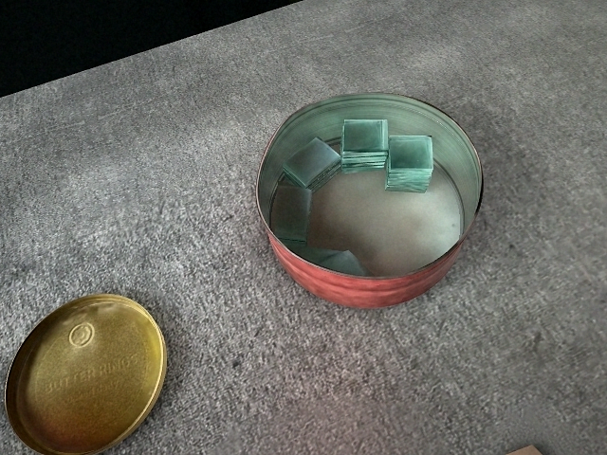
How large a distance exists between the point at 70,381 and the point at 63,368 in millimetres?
17

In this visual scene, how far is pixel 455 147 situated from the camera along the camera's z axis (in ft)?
1.57

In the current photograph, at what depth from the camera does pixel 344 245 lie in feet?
1.61

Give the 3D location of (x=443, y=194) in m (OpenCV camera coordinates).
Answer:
(0.162, -0.038, 0.514)

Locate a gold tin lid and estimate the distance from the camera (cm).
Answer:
[69,358], 45.1 cm

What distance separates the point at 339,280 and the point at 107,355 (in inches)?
9.82

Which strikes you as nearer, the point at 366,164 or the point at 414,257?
the point at 414,257

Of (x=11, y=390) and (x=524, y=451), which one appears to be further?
(x=11, y=390)

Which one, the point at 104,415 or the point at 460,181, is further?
the point at 460,181

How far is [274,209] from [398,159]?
0.15 m

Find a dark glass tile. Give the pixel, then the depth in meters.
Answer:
[321, 160], 0.512 meters

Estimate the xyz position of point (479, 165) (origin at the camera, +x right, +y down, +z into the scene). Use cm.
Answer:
(17.2, -6.1, 43.5)

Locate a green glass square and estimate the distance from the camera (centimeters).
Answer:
(373, 130), 50.9 centimeters

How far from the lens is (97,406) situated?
427mm

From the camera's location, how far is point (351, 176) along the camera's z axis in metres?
0.53

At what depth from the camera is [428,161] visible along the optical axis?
48.2 centimetres

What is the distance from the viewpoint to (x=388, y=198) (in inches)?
20.31

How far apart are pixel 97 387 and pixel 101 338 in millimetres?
48

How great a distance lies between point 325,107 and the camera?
0.50 metres

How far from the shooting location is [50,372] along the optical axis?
446mm
